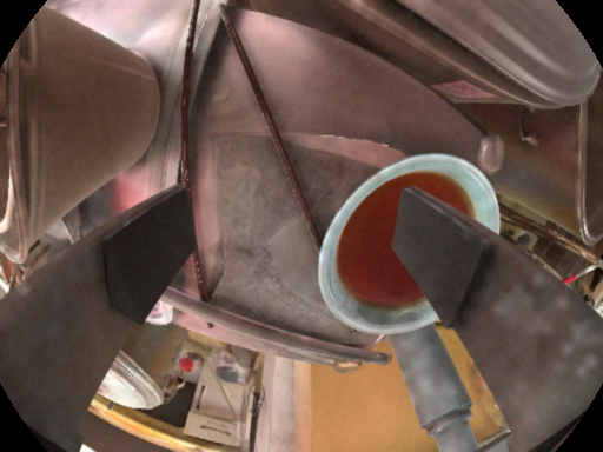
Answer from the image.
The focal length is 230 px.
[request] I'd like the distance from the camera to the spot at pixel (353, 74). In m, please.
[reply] 0.163 m.
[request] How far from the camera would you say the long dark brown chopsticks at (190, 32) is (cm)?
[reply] 11.9 cm.
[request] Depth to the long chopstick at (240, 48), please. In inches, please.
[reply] 5.3 in.
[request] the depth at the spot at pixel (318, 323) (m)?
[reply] 0.272 m.
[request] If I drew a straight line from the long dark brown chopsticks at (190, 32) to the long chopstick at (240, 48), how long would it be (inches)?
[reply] 1.7 in.
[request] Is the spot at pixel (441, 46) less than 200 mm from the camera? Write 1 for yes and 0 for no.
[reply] 1
